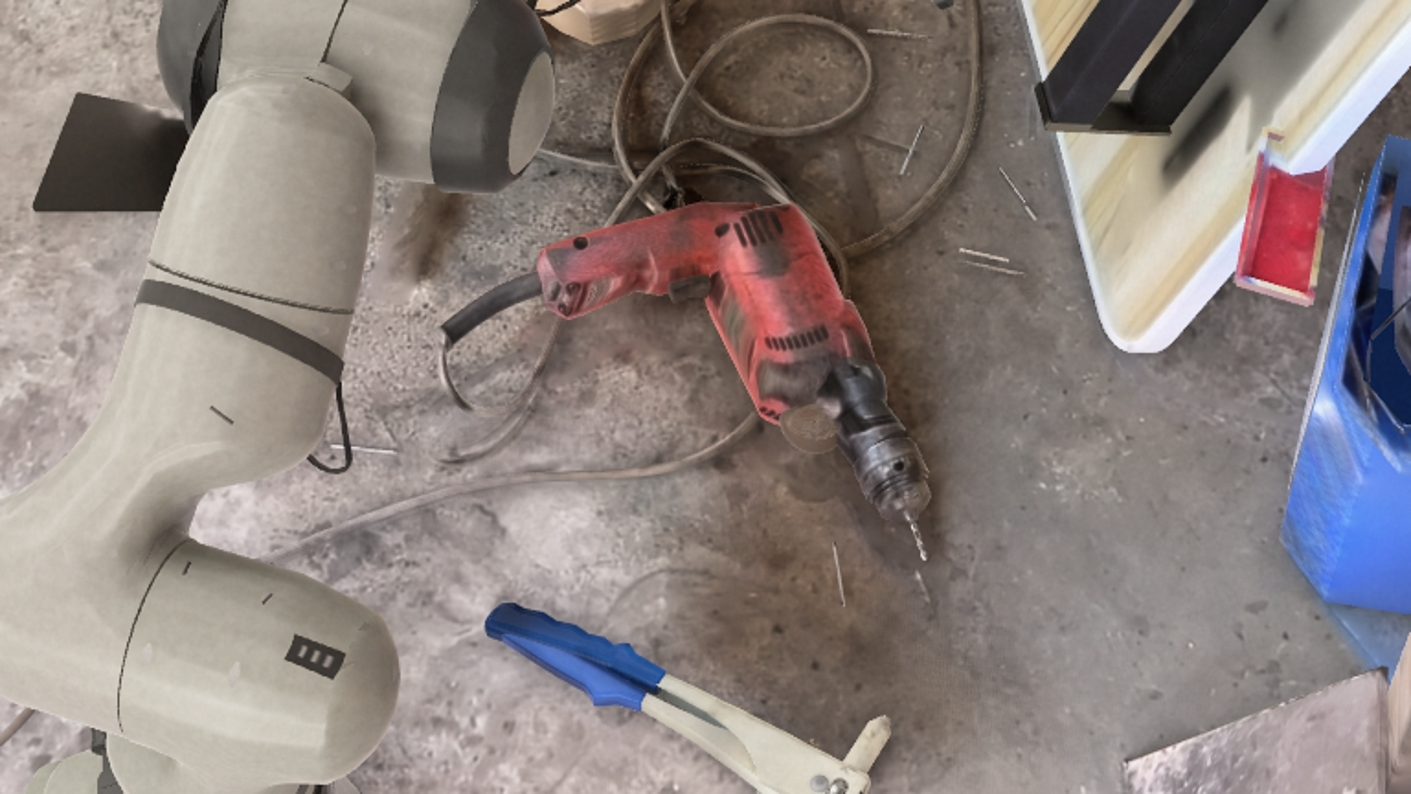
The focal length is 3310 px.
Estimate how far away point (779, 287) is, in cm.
214.8
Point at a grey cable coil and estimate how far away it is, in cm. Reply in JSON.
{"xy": [702, 105], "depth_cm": 229.6}
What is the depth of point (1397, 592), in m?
2.084
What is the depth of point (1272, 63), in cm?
200.7
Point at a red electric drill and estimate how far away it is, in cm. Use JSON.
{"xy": [748, 285], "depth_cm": 215.0}
